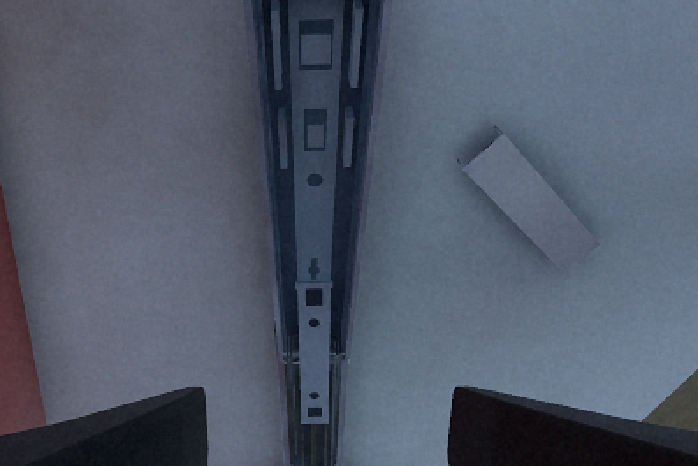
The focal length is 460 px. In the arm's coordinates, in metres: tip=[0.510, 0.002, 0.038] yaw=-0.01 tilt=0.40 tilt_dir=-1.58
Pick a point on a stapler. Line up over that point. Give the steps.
Stapler: pixel (292, 14)
Spot straight below the gripper: (317, 250)
Error right in the image ≈ -0.006 m
Error up in the image ≈ 0.055 m
Image right, in the arm's axes = (cos(yaw), sin(yaw)) = (cos(-0.01), sin(-0.01)) = (1.000, -0.010)
Image up, in the arm's axes = (-sin(yaw), cos(yaw)) = (0.010, 1.000)
Move = error right × image right + error up × image up = -0.006 × (1.000, -0.010) + 0.055 × (0.010, 1.000) = (-0.005, 0.055) m
Target = tip + move = (0.510, 0.002) + (-0.005, 0.055) = (0.505, 0.057) m
Length of the move = √((-0.005)² + 0.055²) = 0.055 m
Lined up already (within 0.02 m)? 0.055 ≥ 0.02, so no
